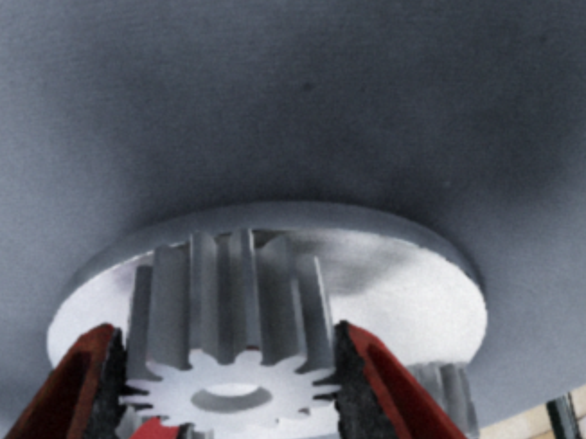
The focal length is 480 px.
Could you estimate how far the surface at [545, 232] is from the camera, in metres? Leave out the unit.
0.119
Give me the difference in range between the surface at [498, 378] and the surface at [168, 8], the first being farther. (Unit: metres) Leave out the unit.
0.123
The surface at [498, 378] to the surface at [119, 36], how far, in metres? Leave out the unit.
0.195
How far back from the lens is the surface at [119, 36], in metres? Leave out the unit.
0.069
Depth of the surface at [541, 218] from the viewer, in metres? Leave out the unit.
0.114
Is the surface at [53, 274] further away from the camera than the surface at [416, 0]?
Yes
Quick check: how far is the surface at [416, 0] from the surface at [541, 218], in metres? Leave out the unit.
0.070
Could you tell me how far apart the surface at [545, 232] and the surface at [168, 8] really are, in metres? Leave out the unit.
0.107
